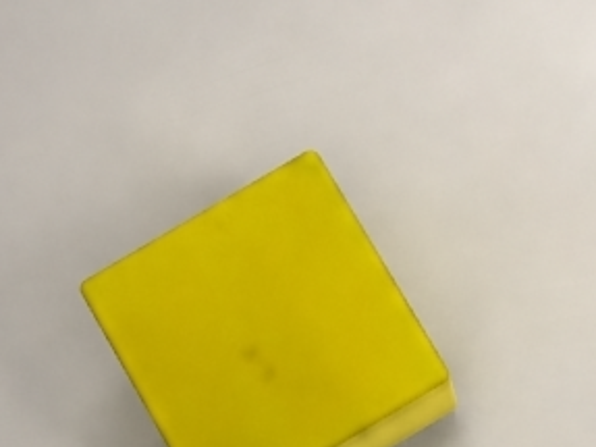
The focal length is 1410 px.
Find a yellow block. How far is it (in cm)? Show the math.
Pixel: (223, 354)
Edge pixels: (151, 415), (390, 273)
Apparent span = √((390 - 151)² + (415 - 273)²) = 278 px
Real span ≈ 4.9 cm
Distance from the camera = focal length · real span / apparent span = 1410 · 4.9 / 278 = 24.9 cm
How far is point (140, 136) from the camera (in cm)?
30.5
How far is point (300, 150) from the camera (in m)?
0.304
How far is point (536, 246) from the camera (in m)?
0.300
